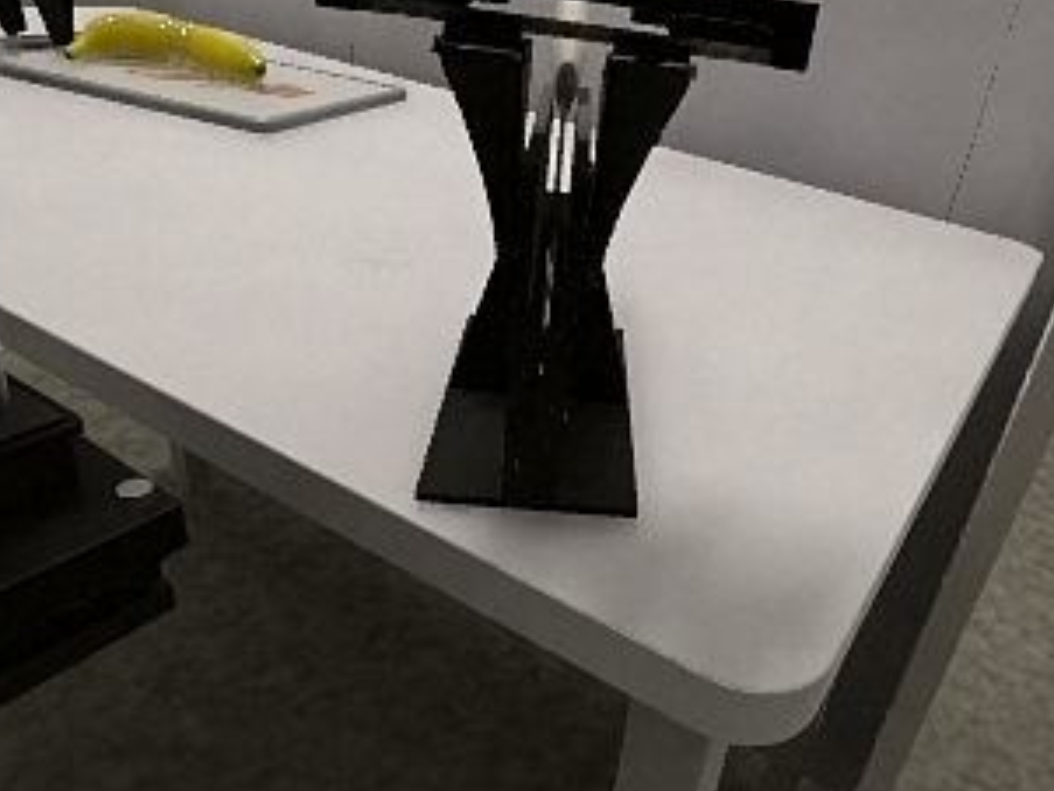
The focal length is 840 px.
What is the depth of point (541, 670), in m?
1.208
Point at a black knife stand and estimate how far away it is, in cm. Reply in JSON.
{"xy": [502, 393], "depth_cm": 36.5}
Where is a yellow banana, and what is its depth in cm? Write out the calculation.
Location: (127, 36)
Edges: (81, 33), (261, 55)
Apparent size = √((261 − 81)² + (55 − 33)²) = 181 px
Real size ≈ 17.4 cm
Depth = focal length × real size / apparent size = 840 × 17.4 / 181 = 80.8 cm
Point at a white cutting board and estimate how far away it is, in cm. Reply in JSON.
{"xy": [211, 92], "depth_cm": 74.5}
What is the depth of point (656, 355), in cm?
43.1
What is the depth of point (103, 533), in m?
0.222
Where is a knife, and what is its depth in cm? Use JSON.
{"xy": [565, 61], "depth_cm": 32.8}
